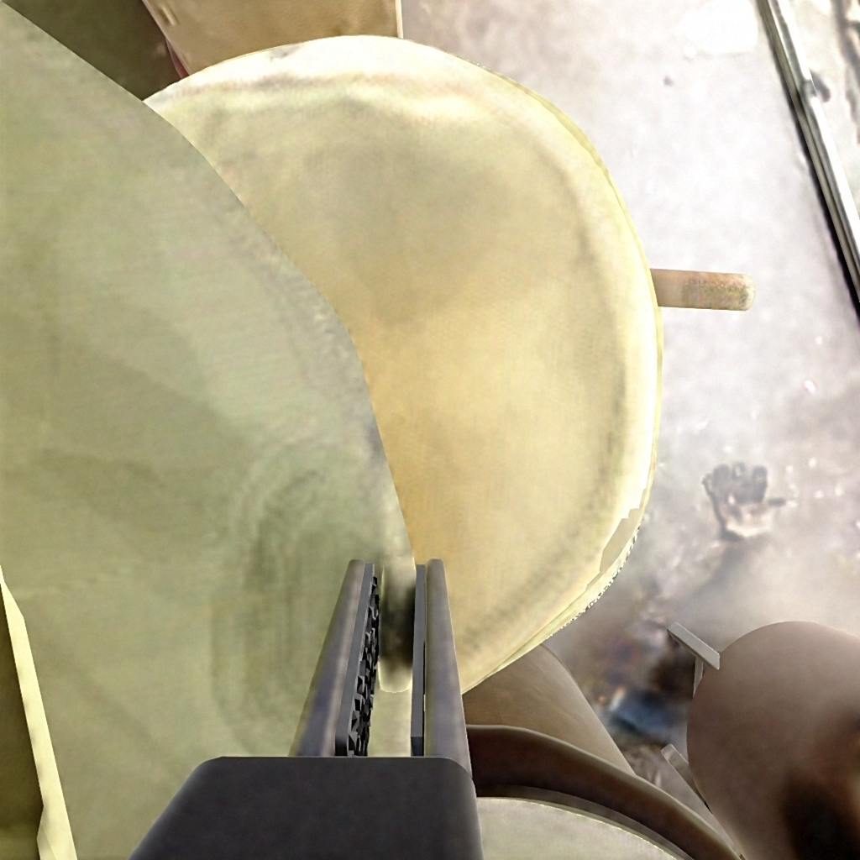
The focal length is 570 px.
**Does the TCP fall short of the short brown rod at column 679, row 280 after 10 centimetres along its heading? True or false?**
true

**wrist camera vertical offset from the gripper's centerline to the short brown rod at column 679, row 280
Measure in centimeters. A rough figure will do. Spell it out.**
up: five centimetres

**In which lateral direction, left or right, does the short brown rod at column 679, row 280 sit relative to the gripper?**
right

